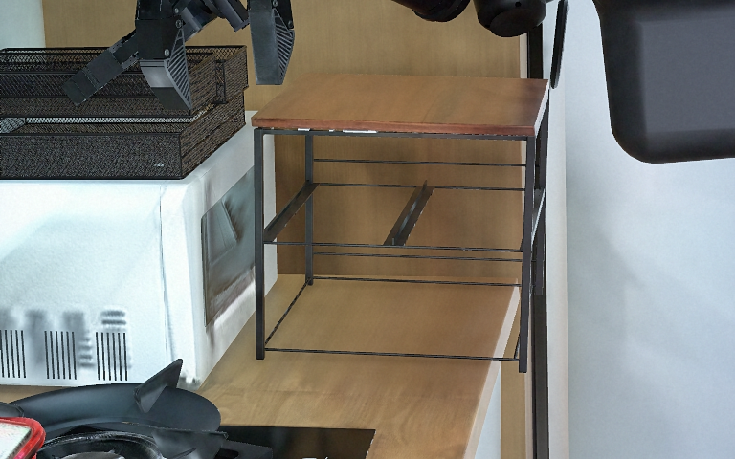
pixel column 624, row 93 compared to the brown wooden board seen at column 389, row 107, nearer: pixel column 624, row 93
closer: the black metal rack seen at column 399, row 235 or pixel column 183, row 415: pixel column 183, row 415
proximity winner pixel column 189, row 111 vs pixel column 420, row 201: pixel column 189, row 111
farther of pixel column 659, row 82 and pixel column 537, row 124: pixel column 537, row 124
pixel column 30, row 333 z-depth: 1.78 metres
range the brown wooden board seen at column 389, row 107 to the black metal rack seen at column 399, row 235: 0.14 metres
